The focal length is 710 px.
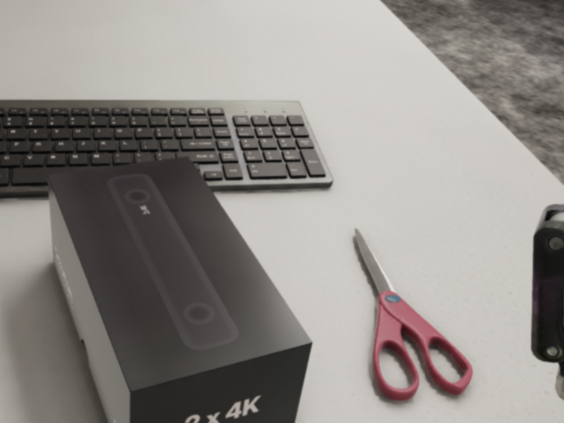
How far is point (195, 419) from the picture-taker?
38.4cm

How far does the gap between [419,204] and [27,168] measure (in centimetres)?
34.7

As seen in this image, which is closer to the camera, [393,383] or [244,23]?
[393,383]

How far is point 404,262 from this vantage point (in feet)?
1.918

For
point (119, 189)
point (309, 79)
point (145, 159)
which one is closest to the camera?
point (119, 189)

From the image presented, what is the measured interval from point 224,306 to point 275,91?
1.474 ft

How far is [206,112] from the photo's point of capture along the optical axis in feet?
2.322

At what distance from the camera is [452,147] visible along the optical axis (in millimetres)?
758

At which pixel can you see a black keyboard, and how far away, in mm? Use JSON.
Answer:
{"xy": [233, 146], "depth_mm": 668}

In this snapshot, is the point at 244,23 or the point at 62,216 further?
the point at 244,23

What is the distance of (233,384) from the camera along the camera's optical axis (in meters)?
0.381

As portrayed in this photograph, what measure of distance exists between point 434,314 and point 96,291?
0.260m

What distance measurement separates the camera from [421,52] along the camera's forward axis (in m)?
0.966

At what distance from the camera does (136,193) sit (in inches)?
18.99

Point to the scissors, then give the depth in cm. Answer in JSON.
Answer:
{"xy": [402, 319], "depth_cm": 51.5}

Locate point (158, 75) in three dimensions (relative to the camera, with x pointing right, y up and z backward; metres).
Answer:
(-0.139, 0.153, -0.805)

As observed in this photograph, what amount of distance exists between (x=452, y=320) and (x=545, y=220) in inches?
10.24

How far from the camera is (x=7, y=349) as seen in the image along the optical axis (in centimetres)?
45.7

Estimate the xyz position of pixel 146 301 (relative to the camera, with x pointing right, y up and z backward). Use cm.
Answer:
(-7.6, -5.0, -40.0)
